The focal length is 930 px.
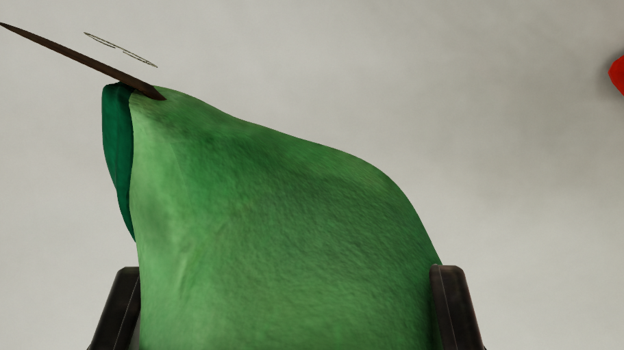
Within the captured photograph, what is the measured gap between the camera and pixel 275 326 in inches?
5.25

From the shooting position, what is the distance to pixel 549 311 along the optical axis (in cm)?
32.2

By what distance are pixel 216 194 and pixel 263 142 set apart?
1.7cm

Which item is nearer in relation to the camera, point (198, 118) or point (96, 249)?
point (198, 118)

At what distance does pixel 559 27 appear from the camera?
0.270 m

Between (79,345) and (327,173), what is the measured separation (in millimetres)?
210

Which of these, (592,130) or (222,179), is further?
(592,130)

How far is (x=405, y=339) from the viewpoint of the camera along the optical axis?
13.9 centimetres

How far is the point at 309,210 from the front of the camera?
0.474ft

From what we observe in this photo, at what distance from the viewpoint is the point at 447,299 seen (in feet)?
0.471

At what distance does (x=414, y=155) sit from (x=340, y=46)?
4.3cm

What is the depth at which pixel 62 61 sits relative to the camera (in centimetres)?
28.0

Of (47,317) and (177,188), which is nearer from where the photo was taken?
(177,188)

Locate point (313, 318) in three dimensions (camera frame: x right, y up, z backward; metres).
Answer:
(0.000, -0.021, -0.135)

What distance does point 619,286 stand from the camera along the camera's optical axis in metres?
0.316

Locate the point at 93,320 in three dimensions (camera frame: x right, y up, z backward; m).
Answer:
(-0.077, -0.052, -0.329)

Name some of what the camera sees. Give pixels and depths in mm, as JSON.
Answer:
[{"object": "green toy", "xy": [279, 307], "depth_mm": 134}]

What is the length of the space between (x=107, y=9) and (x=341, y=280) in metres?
0.160
